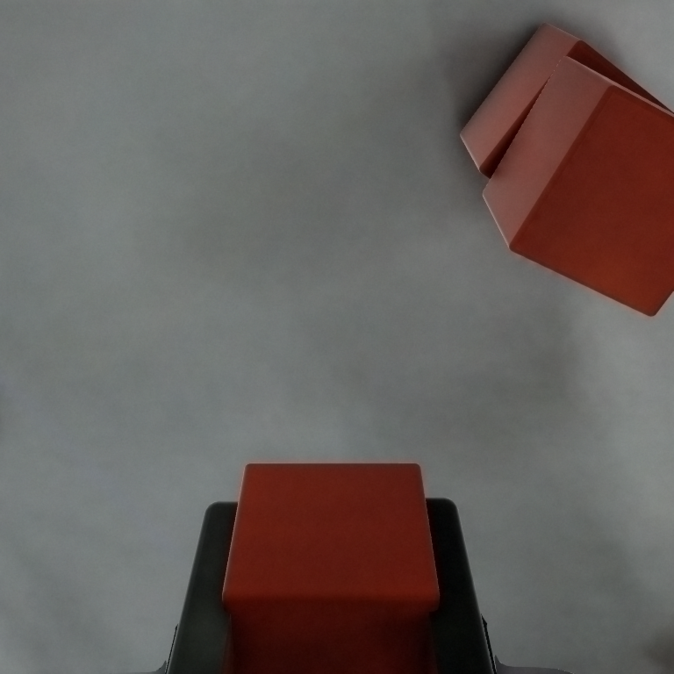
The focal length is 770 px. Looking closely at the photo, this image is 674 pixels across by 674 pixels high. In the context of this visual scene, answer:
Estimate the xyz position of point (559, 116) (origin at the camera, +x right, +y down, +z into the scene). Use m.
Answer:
(0.032, -0.032, 0.112)

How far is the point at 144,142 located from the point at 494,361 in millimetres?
90

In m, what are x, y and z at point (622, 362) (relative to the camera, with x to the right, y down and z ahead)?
(0.066, 0.006, 0.178)

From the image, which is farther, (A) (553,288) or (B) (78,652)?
(B) (78,652)

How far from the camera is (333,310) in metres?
0.172

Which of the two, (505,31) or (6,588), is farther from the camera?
(6,588)

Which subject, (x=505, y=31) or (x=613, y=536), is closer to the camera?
(x=505, y=31)

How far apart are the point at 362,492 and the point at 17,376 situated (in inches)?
4.32

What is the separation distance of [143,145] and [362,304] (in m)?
0.057

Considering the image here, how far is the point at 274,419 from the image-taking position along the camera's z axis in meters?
0.187

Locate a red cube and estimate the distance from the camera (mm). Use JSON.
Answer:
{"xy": [613, 176], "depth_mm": 105}

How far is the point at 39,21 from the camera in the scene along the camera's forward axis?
14.4 cm

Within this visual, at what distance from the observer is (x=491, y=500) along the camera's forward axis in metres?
0.198

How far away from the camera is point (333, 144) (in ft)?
0.508

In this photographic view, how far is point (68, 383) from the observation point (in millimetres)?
182

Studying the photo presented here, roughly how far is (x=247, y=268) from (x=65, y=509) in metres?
0.085

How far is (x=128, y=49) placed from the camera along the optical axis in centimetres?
14.6

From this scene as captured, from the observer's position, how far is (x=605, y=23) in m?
0.144
